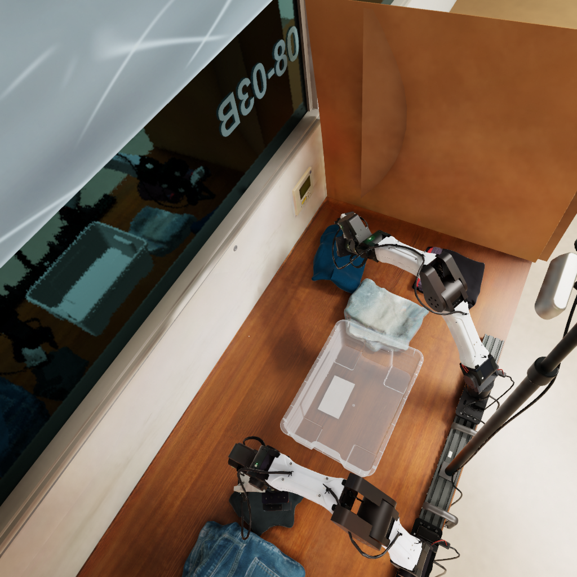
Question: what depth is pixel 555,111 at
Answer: Approx. 116 centimeters.

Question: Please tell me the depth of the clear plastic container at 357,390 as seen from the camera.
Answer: Approx. 142 centimeters.

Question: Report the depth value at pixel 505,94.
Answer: Approx. 119 centimeters.

